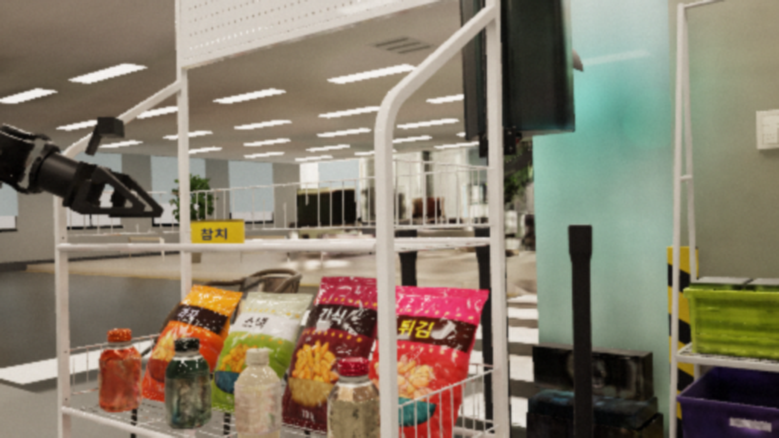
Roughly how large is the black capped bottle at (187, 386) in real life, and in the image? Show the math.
Physical span ≈ 11.0 cm
Opposite edges: (187, 351), (187, 428)
Span in pixels = 428 − 351 = 77 px
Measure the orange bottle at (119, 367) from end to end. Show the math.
Physical span ≈ 11.1 cm
Opposite edges: (118, 342), (121, 411)
Span in pixels = √((121 − 118)² + (411 − 342)²) = 69 px
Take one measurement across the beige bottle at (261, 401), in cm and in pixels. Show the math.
Physical span ≈ 6.2 cm
Opposite edges: (234, 401), (281, 401)
Span in pixels = 281 − 234 = 47 px
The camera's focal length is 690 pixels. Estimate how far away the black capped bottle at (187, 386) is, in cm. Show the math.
Distance from the camera = focal length × physical span ÷ span in pixels = 690 × 11.0 ÷ 77 = 98.6 cm
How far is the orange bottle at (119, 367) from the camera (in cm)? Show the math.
Distance from the camera = focal length × physical span ÷ span in pixels = 690 × 11.1 ÷ 69 = 111.0 cm
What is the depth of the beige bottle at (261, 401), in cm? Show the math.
Distance from the camera = focal length × physical span ÷ span in pixels = 690 × 6.2 ÷ 47 = 91.0 cm
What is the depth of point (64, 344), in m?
1.14
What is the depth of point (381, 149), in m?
0.72
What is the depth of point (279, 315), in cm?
113.1
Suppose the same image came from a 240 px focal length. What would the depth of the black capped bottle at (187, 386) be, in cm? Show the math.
Distance from the camera = focal length × physical span ÷ span in pixels = 240 × 11.0 ÷ 77 = 34.3 cm
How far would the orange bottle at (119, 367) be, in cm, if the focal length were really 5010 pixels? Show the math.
Distance from the camera = focal length × physical span ÷ span in pixels = 5010 × 11.1 ÷ 69 = 806.0 cm
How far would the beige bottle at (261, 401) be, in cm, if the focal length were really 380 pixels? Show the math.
Distance from the camera = focal length × physical span ÷ span in pixels = 380 × 6.2 ÷ 47 = 50.1 cm
